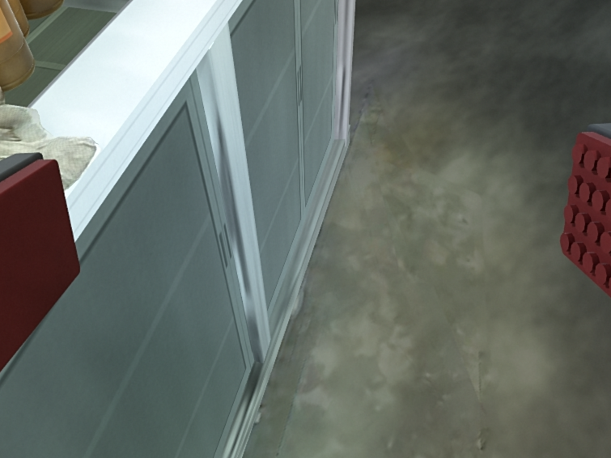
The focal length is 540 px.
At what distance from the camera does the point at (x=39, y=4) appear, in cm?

The depth is 50.0 cm.

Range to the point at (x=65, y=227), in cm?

Roughly 9.1 cm.

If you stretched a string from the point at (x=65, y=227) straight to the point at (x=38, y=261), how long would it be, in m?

0.011 m or so.

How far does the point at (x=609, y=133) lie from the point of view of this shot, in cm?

The point at (x=609, y=133) sits about 8.4 cm away.

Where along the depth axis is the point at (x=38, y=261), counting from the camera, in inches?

That's 3.2 in.

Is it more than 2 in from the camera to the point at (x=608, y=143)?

Yes.

